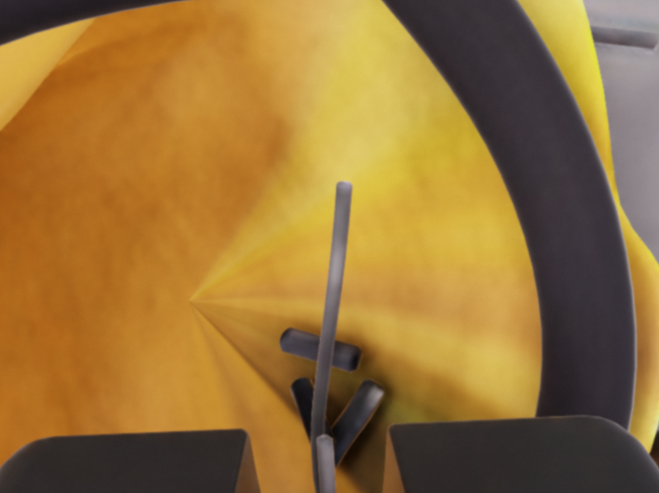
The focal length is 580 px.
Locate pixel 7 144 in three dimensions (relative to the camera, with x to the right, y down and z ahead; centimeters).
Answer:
(-9.8, -3.1, 17.6)

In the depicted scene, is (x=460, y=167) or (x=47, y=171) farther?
(x=47, y=171)

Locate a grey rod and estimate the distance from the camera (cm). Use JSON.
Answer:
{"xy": [327, 454], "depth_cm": 13.7}

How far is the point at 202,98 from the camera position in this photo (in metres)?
0.19

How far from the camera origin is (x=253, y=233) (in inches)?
8.29

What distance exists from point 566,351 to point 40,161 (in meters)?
0.16

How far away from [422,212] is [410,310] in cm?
3.3

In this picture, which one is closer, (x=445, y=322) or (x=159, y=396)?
(x=445, y=322)

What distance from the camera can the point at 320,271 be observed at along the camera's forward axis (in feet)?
0.66

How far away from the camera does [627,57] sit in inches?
7.28

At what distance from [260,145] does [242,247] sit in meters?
0.04

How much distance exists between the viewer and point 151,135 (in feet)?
0.64

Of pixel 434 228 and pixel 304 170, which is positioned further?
pixel 304 170

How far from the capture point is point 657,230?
0.18m

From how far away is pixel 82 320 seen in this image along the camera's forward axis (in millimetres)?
211

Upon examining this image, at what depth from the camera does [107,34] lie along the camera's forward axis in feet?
0.50

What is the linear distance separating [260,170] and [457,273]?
76 mm

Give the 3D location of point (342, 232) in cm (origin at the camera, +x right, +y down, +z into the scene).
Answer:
(0.3, -0.3, 12.6)
